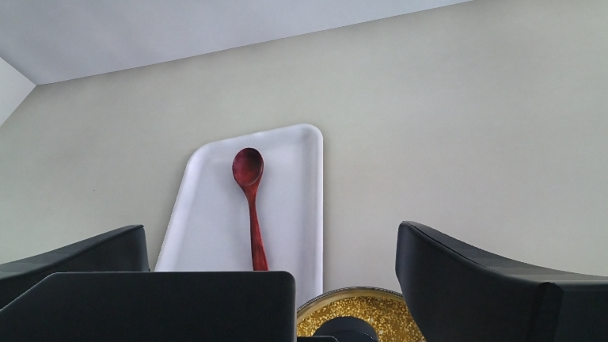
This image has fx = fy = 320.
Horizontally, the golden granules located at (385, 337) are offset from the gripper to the right.
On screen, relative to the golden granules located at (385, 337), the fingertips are higher.
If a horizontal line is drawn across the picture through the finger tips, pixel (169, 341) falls below it.
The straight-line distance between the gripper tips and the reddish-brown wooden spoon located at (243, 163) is 296mm.
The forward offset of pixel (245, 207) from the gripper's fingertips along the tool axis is 250mm.
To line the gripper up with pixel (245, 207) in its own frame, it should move 58mm left and 77mm down.
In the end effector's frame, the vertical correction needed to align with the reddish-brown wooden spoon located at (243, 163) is 31mm down.
